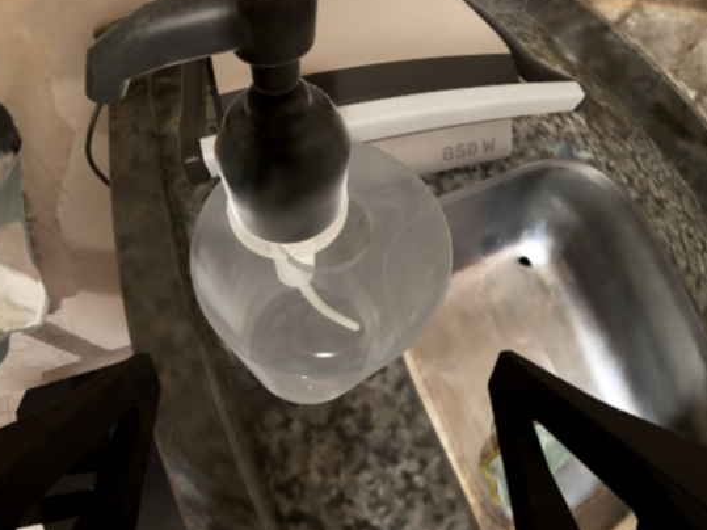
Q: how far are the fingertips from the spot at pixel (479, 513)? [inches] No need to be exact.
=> 14 in
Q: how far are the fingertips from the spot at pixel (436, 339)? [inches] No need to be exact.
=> 13 in
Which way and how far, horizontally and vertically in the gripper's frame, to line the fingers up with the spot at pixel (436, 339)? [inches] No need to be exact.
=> right by 5 in / down by 8 in
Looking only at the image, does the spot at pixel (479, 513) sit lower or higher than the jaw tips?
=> lower
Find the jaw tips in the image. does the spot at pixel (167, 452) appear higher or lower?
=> lower
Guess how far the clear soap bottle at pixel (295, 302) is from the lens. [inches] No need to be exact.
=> 3 in
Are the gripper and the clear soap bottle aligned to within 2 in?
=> yes
